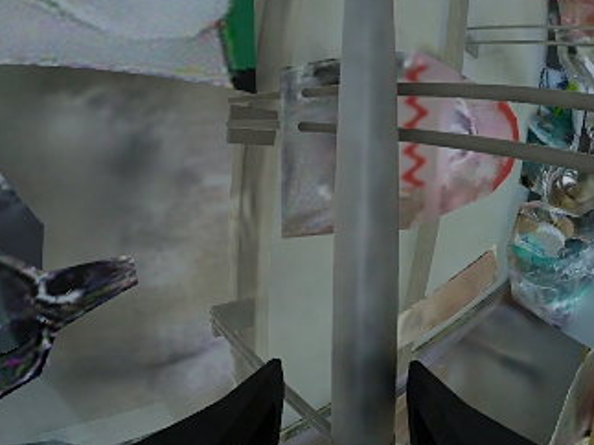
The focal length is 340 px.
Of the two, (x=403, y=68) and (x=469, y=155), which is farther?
(x=469, y=155)

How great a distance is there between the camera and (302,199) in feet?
0.51

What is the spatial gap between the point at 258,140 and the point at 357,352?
16.1 cm

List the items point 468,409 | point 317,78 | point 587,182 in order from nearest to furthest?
point 468,409, point 317,78, point 587,182

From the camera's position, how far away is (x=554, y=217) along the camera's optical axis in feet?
1.95

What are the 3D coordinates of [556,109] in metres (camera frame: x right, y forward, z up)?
(0.617, 0.629, 0.283)

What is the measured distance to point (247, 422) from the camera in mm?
68

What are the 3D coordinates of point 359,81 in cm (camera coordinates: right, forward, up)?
(1.7, 9.1, 4.0)

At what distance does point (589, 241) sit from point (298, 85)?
2.465ft

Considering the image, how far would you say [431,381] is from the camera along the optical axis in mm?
78

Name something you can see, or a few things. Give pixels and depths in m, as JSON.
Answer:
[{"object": "long-handled utensil", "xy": [370, 216], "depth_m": 0.091}, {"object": "packaging", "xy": [558, 282], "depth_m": 0.591}]

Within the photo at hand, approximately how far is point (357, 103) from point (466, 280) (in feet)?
0.65

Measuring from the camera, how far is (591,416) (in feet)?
0.37

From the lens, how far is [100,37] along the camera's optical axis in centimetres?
10.0

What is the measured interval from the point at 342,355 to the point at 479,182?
0.19 m

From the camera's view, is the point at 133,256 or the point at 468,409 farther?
the point at 133,256

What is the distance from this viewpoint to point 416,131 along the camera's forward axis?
0.10 m

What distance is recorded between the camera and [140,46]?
112mm
